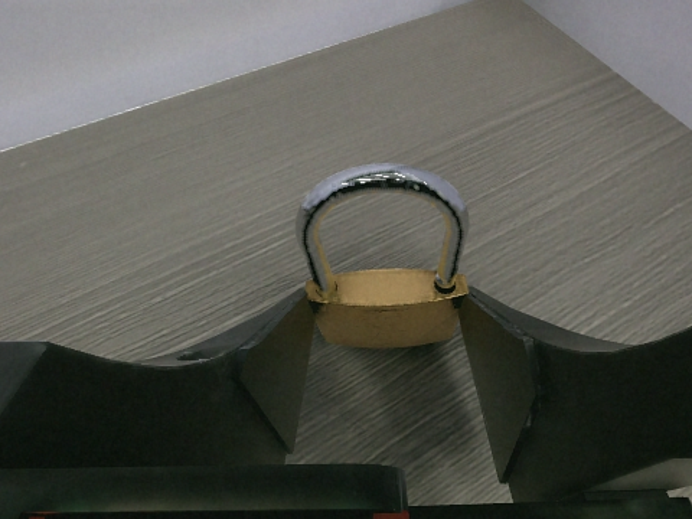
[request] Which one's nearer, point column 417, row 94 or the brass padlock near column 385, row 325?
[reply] The brass padlock near column 385, row 325.
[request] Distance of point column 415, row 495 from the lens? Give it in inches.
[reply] Around 5.7 in.
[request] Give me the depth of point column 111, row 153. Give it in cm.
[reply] Around 25.7 cm.
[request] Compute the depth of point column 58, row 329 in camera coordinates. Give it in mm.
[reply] Around 200 mm.
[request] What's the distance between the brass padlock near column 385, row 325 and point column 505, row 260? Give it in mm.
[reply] Around 93 mm.
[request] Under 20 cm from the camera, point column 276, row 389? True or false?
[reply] True.
